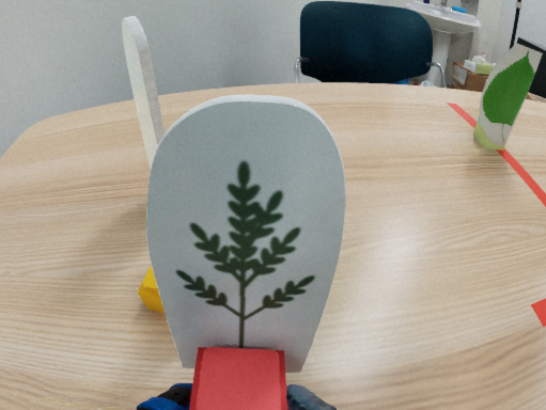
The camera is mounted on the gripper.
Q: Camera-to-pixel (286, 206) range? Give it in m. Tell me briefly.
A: Around 0.073 m.
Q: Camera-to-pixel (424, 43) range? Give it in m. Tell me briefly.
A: Around 0.866 m.
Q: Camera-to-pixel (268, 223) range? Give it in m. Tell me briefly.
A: Around 0.075 m.
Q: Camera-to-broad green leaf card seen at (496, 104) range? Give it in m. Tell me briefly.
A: Around 0.273 m.
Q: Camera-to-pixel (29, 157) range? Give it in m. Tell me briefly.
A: Around 0.324 m.
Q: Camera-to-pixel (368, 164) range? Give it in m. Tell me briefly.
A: Around 0.285 m.
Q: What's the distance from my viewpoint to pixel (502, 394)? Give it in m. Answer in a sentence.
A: It's about 0.126 m away.
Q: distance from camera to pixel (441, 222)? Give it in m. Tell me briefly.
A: Maybe 0.229 m.
